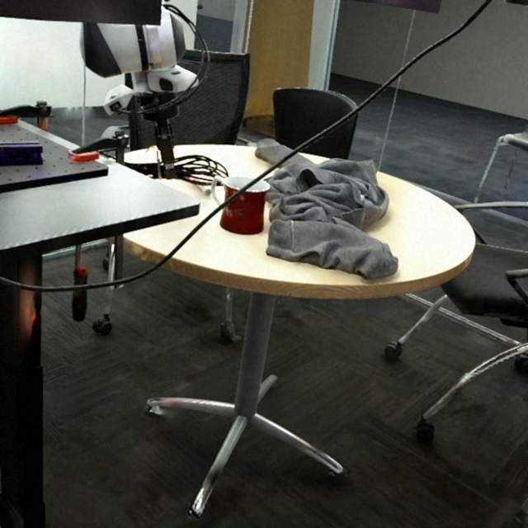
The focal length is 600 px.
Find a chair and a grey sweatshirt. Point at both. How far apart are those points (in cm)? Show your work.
Chair: pixel (484, 274), depth ≈ 183.8 cm
Grey sweatshirt: pixel (332, 201), depth ≈ 122.0 cm
Offset in the image plane ≈ 56.0 cm
Depth offset = 183.8 - 122.0 = 61.8 cm
Distance = √(offset in the image plane² + depth offset²) = √(56.0² + 61.8²) = 83.4 cm
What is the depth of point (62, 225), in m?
0.643
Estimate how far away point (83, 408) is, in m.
1.781
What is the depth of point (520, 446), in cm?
190.7
